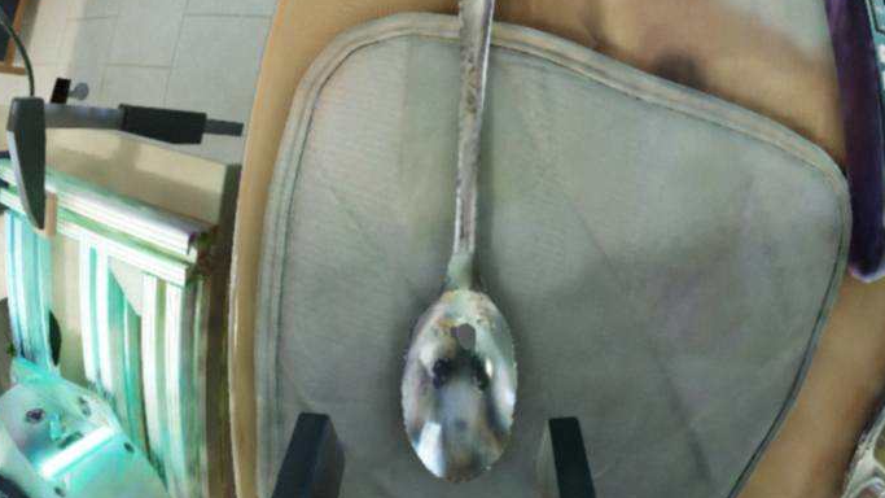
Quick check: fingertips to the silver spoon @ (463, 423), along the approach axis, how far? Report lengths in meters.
0.019 meters
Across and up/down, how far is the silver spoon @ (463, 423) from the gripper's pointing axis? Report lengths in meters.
Right 0.006 meters and down 0.019 meters
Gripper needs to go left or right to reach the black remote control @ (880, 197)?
Right
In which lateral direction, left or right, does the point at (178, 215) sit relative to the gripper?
Left
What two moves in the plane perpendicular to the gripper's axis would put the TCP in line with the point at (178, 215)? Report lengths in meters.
Left 0.191 meters and down 0.015 meters
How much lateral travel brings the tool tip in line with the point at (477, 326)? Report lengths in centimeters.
Right 1.0 centimeters
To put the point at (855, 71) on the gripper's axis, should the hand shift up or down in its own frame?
Up
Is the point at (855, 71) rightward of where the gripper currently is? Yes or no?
Yes
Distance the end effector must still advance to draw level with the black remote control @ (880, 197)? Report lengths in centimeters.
3.4 centimeters
